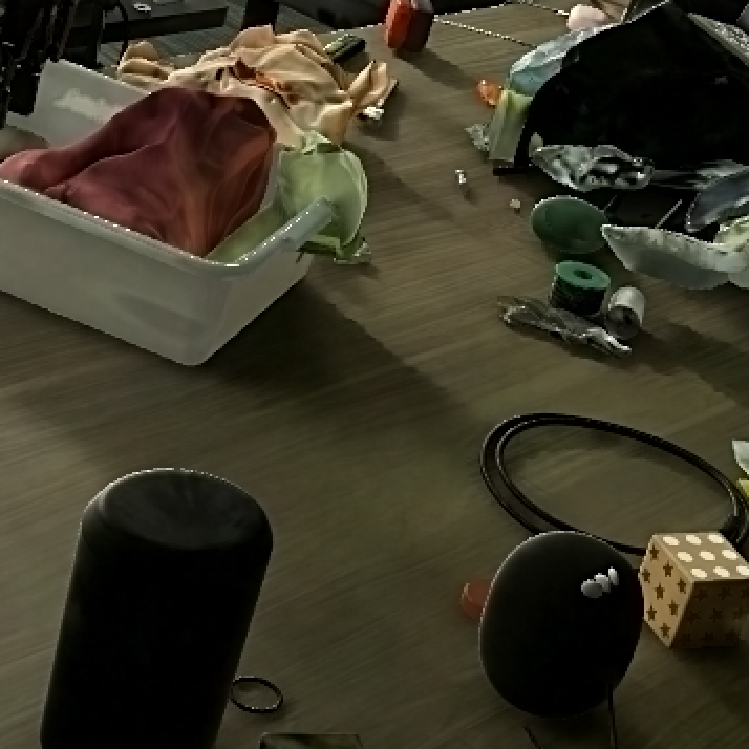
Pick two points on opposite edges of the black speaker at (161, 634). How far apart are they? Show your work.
True size ≈ 10.0 cm
Edge pixels: (63, 614), (243, 651)
Size in the image = √((243 - 63)² + (651 - 614)²) = 184 px
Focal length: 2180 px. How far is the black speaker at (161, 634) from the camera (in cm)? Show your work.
Distance from the camera = focal length · true size / size in the image = 2180 · 10.0 / 184 = 118.5 cm
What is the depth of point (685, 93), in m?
2.102
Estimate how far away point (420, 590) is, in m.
1.452
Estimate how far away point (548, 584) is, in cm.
131.2
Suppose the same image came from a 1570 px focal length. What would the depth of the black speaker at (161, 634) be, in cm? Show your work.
Distance from the camera = focal length · true size / size in the image = 1570 · 10.0 / 184 = 85.3 cm
